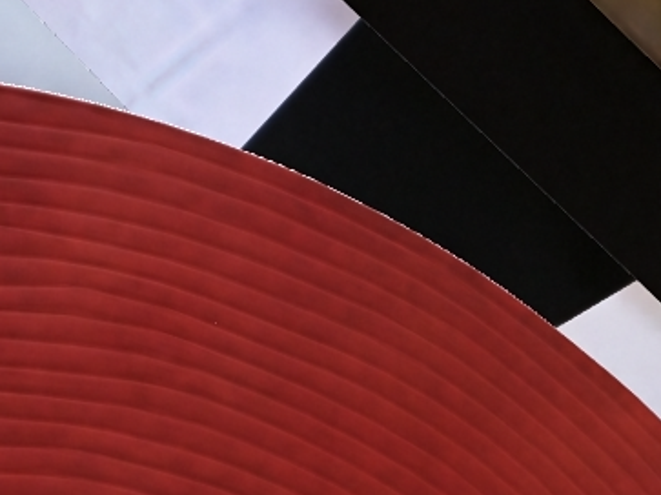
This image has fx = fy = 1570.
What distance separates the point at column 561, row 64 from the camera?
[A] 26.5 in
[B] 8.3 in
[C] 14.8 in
C

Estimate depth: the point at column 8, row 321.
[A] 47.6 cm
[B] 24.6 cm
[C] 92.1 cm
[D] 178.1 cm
B

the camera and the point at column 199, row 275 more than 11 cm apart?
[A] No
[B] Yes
B

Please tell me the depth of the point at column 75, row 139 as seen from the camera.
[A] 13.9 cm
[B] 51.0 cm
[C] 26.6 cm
C

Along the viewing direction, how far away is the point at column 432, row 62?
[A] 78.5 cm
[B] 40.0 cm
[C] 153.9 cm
B

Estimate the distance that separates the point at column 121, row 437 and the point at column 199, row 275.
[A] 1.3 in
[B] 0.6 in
A

